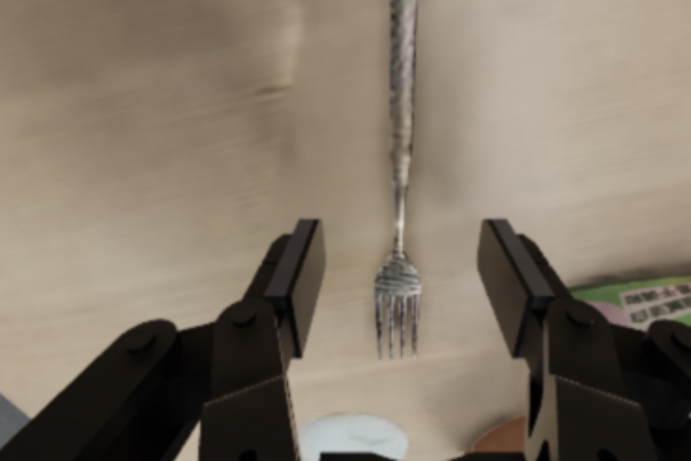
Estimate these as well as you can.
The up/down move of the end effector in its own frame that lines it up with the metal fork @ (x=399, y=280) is 5 cm down.
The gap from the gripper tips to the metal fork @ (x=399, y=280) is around 6 cm.
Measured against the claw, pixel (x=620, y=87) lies right.
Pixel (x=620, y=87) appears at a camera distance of 13 cm.
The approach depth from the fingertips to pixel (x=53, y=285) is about 4 cm.
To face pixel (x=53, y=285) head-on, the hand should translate 17 cm left and 5 cm down.
